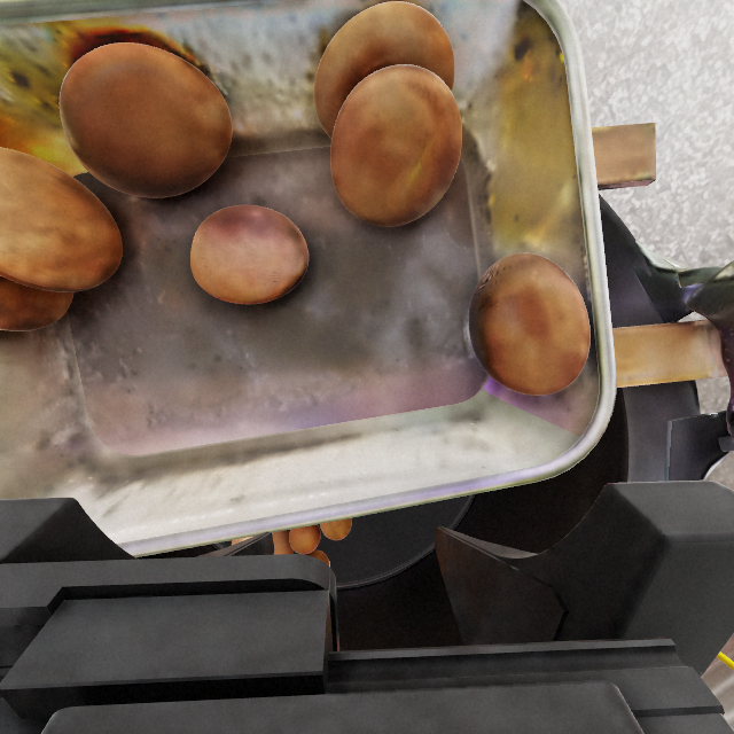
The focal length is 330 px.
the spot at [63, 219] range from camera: 176 millimetres.
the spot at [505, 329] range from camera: 196 millimetres.
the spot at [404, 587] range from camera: 417 millimetres.
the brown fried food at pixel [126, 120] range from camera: 166 millimetres.
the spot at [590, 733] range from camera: 26 millimetres.
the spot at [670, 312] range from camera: 258 millimetres.
